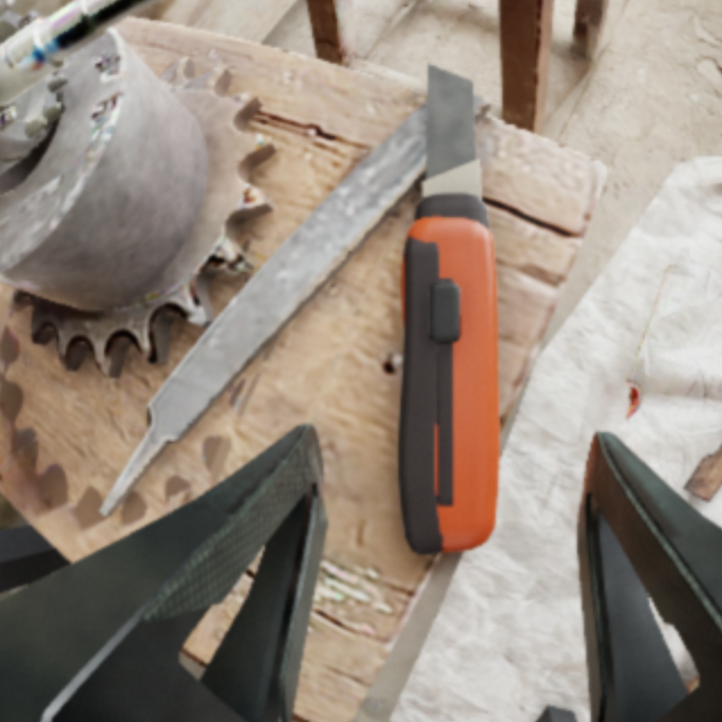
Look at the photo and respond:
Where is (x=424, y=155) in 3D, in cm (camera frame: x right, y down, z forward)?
(2.2, -7.6, 17.7)

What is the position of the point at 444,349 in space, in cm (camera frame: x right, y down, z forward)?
(2.6, -0.3, 15.8)

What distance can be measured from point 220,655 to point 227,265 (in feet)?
0.451

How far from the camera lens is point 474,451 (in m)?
0.153

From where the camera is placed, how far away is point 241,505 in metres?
0.072

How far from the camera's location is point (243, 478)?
0.261 feet

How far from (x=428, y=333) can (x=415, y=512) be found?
0.186 feet

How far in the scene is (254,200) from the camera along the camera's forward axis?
185 mm

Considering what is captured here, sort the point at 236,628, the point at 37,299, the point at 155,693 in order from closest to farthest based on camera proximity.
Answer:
the point at 155,693 < the point at 236,628 < the point at 37,299

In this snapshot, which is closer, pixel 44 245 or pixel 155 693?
pixel 155 693

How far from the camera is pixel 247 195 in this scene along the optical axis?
0.607 feet

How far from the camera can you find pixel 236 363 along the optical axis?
0.185 metres

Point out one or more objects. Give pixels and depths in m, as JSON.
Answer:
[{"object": "grey flat file", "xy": [218, 365], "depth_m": 0.186}]

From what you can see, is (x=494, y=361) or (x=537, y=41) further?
(x=537, y=41)

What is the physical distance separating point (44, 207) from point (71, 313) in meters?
0.077

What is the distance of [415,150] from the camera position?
0.178 metres

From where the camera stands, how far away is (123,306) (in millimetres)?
192

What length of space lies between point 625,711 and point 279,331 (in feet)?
0.521
